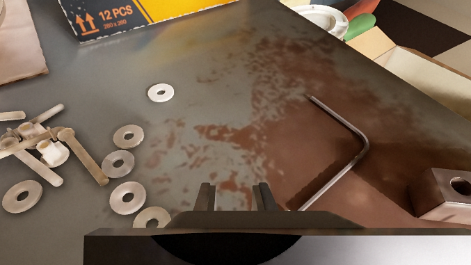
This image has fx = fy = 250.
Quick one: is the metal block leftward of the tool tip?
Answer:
no
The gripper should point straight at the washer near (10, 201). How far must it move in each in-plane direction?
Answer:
left by 179 mm, down by 41 mm
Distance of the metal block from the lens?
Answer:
172 mm
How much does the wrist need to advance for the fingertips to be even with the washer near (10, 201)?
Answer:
63 mm
